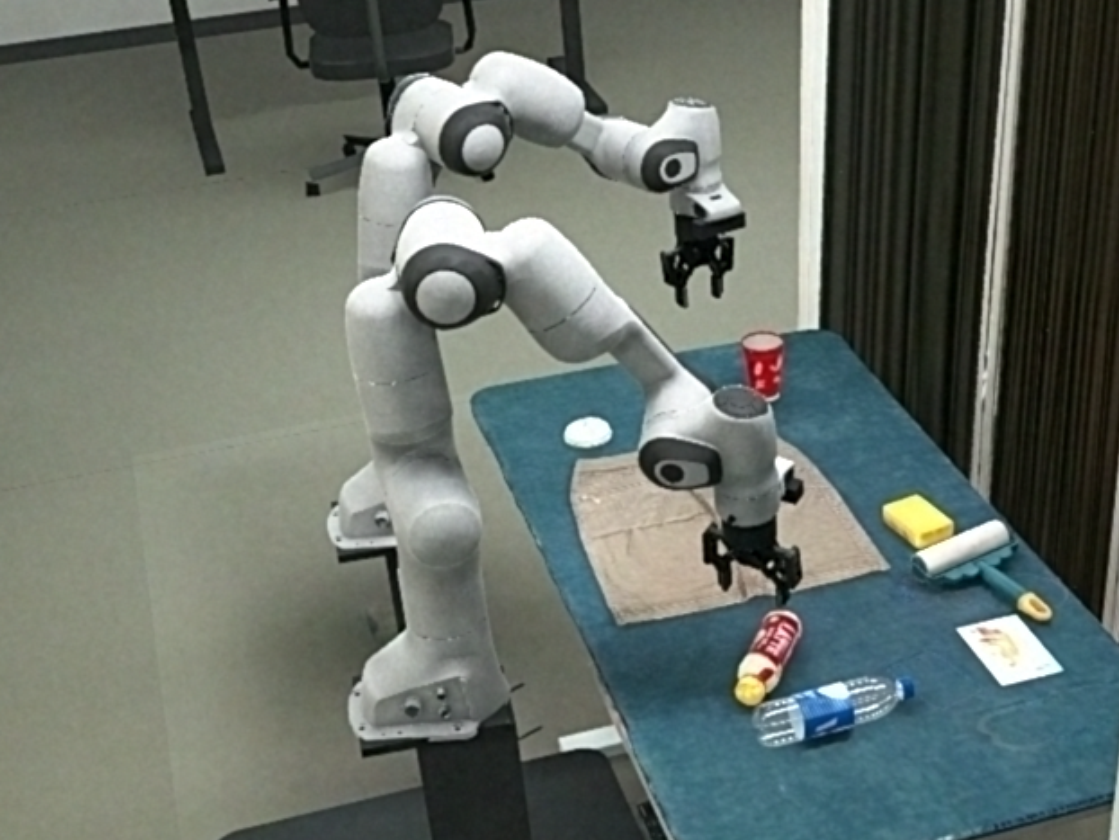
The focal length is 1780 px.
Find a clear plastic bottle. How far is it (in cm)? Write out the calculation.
Location: (875, 702)
Opposite edges: (757, 728), (901, 690)
Size in the image = sqrt((901 - 757)**2 + (728 - 690)**2) = 149 px
True size ~ 20.8 cm
Depth = focal length * true size / size in the image = 1780 * 20.8 / 149 = 248.5 cm
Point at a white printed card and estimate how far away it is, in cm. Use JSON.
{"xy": [1026, 661], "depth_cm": 250.9}
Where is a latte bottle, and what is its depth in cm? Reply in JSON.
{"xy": [779, 637], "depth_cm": 249.9}
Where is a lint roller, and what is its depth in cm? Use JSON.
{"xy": [963, 554], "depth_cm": 268.9}
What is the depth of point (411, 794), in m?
3.198
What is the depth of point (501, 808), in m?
2.527
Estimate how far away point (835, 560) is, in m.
2.742
